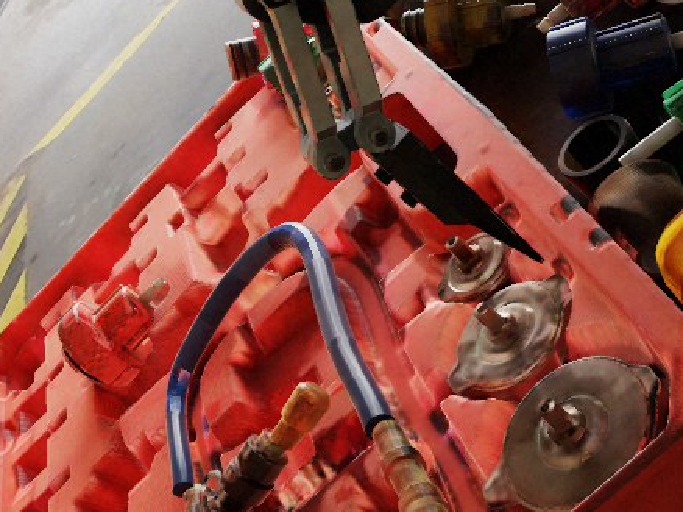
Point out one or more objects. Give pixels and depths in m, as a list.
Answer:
- blue adapter cap (633, 55): 0.534 m
- dark yellow adapter cap (487, 16): 0.666 m

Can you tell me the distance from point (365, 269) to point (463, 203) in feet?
1.039

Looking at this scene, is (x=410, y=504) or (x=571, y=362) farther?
(x=571, y=362)

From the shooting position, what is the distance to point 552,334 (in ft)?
1.443

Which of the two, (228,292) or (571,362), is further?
(228,292)

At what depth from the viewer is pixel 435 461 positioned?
1.514 ft

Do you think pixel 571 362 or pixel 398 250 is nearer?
pixel 571 362

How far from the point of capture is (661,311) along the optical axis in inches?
15.17

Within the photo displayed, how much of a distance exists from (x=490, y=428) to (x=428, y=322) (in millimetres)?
78

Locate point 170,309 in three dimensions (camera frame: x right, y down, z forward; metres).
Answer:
(-0.118, 0.037, 0.707)

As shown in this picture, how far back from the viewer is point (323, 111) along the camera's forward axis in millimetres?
254

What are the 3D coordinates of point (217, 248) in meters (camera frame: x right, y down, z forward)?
(-0.093, -0.005, 0.772)

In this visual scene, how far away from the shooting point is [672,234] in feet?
1.342

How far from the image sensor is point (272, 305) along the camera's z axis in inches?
24.10

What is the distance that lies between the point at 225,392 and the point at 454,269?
16.3 cm

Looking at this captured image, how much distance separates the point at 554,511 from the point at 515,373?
0.073 meters

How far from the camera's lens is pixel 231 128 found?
834 mm

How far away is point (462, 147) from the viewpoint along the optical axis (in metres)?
0.549
